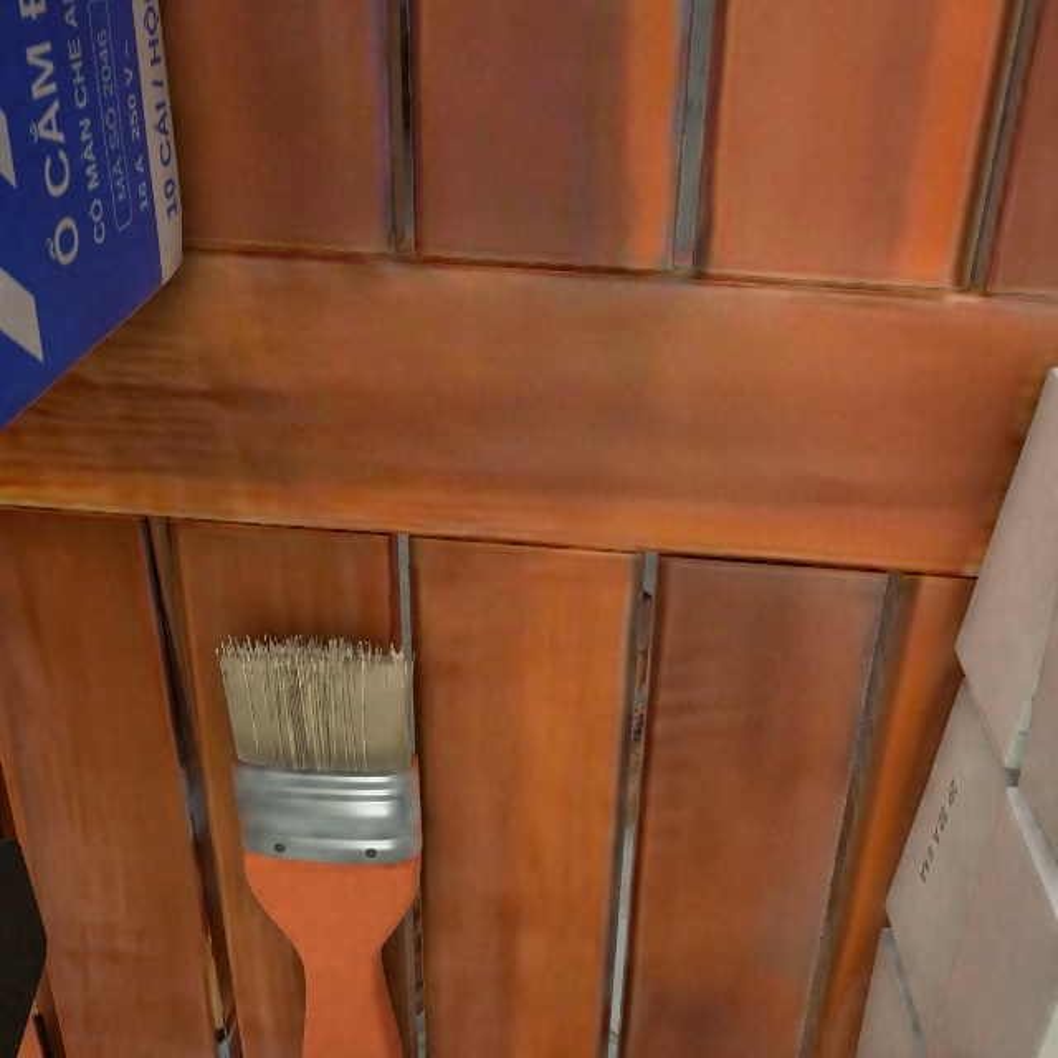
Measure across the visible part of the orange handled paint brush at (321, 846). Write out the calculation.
True span ≈ 3.6 cm
Endpoints: (243, 850), (421, 841)
Span in pixels = sqrt((421 - 243)^2 + (850 - 841)^2) = 178 px
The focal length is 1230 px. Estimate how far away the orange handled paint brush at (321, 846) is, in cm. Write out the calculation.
Depth = focal length * true span / span in pixels = 1230 * 3.6 / 178 = 24.9 cm
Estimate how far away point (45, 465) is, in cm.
21.6
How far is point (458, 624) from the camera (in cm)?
22.5
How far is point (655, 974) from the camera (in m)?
0.26
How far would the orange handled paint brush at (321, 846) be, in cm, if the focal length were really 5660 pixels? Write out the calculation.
Depth = focal length * true span / span in pixels = 5660 * 3.6 / 178 = 114.5 cm
